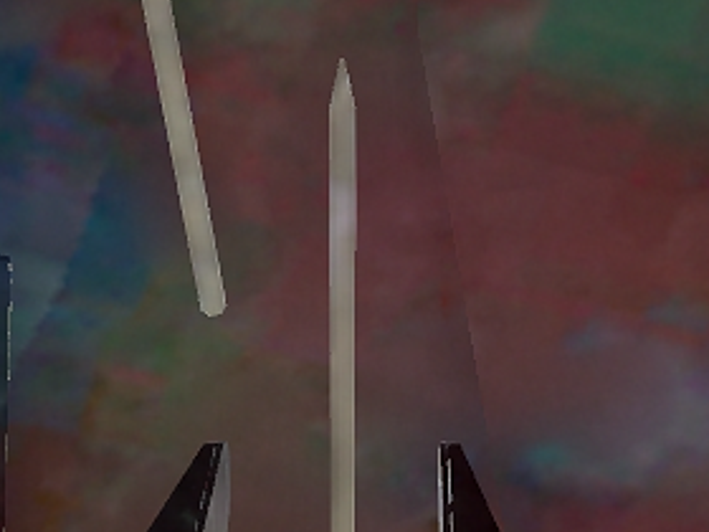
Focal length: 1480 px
The distance between the lens and the point at <431, 257> is 5.9 inches.
In camera coordinates, the mottled red sheet seen at <682, 171> has a depth of 5.7 inches.
The camera sees the point at <163, 378> at a depth of 6.3 inches.
The photo places the point at <191, 158> at a depth of 5.7 inches.
